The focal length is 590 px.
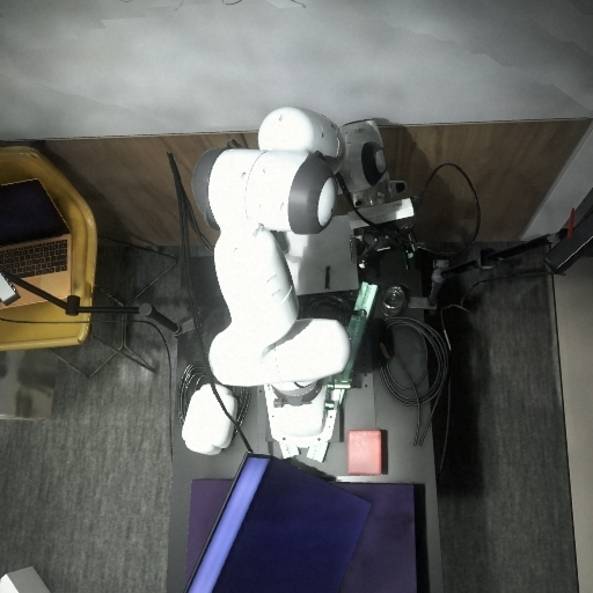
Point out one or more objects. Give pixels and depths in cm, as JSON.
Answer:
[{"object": "black cable coil", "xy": [438, 354], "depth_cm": 139.5}, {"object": "metal container", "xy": [399, 304], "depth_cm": 138.6}, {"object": "yellow chair", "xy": [41, 168], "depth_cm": 161.1}, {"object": "dark purple box", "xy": [372, 566], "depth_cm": 119.2}]

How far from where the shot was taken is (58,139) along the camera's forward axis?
1710 millimetres

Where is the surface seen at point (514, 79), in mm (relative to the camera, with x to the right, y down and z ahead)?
(504, -502, 1371)

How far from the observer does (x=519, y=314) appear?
2.286m

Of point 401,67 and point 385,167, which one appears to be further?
point 401,67

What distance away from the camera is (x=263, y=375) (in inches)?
40.41

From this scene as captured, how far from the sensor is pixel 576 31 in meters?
1.215

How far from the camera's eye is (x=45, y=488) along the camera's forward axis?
234.6 centimetres

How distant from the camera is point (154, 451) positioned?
7.641 feet

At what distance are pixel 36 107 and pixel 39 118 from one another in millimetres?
58

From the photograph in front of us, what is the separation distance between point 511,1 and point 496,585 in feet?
6.010

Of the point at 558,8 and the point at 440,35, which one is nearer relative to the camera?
the point at 558,8

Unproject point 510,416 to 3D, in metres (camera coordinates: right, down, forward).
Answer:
(0.789, 0.443, 2.192)

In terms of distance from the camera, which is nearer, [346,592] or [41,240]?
[346,592]

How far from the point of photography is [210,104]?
59.60 inches

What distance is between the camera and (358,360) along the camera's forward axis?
55.90 inches

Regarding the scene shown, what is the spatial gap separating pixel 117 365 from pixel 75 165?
90.7 centimetres

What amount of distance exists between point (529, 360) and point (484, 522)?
614 millimetres
